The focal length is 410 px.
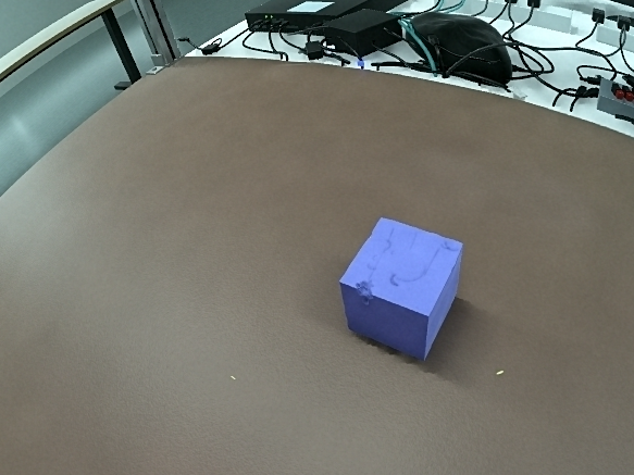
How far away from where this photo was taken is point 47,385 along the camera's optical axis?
0.292m

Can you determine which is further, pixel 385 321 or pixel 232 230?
pixel 232 230

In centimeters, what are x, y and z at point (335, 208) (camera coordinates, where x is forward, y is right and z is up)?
(37.3, 1.7, 2.7)

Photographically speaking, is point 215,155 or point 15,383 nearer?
point 15,383

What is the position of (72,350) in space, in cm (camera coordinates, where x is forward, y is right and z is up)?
(31.4, -21.9, -9.8)

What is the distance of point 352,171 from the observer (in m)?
0.405

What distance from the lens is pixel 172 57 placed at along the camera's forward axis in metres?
0.732

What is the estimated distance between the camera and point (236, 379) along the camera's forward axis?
274mm

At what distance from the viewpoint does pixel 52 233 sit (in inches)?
17.28

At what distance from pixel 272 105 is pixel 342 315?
13.14 inches

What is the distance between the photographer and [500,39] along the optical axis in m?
0.533

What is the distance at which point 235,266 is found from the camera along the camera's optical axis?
1.136 ft

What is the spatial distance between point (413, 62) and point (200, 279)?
44.4 cm

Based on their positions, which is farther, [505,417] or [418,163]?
[418,163]

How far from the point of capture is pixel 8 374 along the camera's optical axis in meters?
0.306

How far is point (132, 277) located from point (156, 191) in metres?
0.124

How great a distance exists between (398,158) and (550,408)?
274 mm
